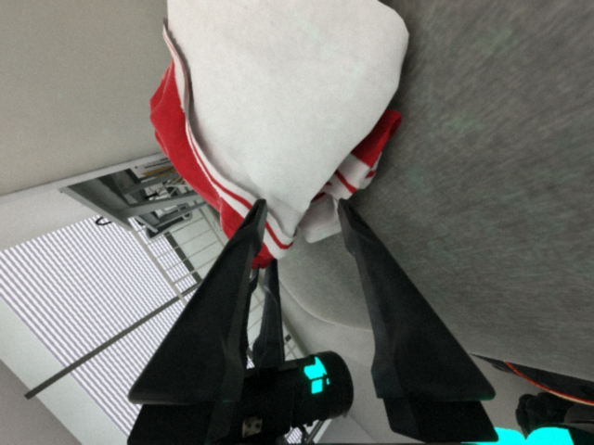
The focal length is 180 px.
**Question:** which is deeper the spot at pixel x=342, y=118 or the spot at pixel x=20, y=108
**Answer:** The spot at pixel x=20, y=108

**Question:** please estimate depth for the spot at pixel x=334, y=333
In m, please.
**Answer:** 1.610 meters

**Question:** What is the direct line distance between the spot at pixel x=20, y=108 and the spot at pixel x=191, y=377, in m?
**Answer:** 0.631 meters

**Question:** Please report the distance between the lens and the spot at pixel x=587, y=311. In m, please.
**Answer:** 0.077 meters

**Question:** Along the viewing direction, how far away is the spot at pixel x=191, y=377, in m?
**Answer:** 0.038 meters

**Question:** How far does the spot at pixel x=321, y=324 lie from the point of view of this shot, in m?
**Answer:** 1.776 meters

